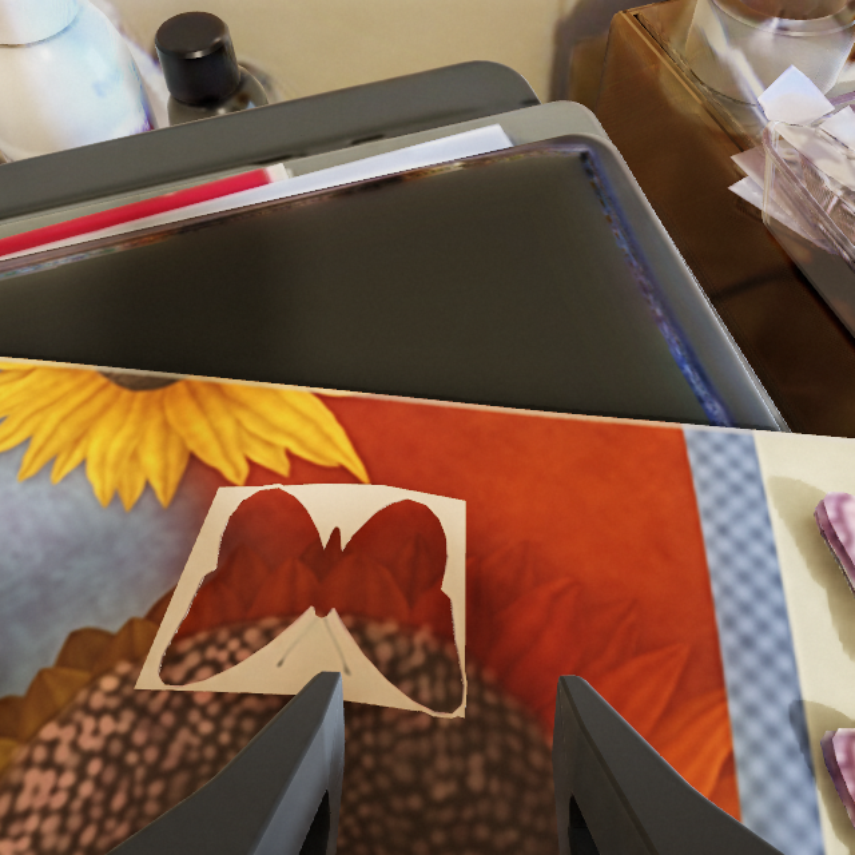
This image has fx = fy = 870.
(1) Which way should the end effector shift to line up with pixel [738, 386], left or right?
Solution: Right.
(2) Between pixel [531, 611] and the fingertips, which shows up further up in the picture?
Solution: Pixel [531, 611].
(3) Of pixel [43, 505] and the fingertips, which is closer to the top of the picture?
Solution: Pixel [43, 505].
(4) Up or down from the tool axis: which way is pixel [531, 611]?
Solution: Down.
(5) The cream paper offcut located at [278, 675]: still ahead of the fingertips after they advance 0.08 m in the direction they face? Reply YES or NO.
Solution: NO.
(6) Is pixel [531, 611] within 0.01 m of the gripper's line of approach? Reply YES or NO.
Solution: NO.
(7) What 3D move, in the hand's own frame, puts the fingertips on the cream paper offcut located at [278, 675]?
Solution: Left by 0.031 m, down by 0.025 m, forward by 0.037 m.
